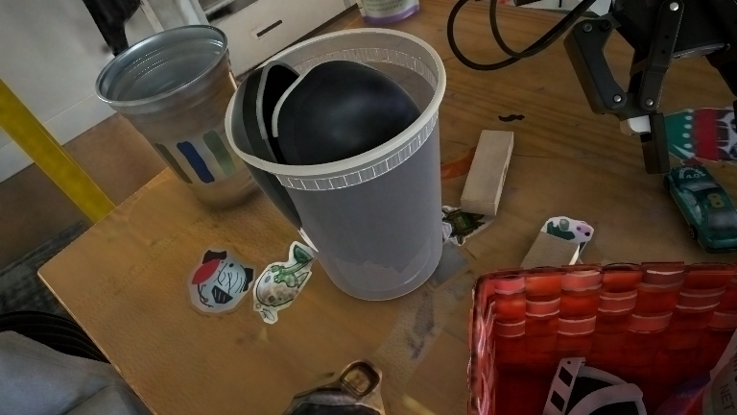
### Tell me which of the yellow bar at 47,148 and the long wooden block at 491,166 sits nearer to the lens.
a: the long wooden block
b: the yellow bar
a: the long wooden block

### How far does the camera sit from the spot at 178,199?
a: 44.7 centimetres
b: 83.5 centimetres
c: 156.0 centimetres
a: 44.7 centimetres

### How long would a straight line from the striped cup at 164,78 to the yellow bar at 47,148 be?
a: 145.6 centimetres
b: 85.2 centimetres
b: 85.2 centimetres

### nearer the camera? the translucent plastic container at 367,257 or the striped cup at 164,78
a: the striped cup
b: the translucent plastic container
b: the translucent plastic container

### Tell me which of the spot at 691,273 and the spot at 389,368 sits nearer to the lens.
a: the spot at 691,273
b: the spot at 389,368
a: the spot at 691,273

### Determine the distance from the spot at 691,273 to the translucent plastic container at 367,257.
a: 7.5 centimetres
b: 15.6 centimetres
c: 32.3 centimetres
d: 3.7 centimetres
b: 15.6 centimetres

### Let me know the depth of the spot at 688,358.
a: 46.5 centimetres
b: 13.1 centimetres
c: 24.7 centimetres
c: 24.7 centimetres

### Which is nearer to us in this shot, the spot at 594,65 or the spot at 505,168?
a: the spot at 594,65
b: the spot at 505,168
a: the spot at 594,65

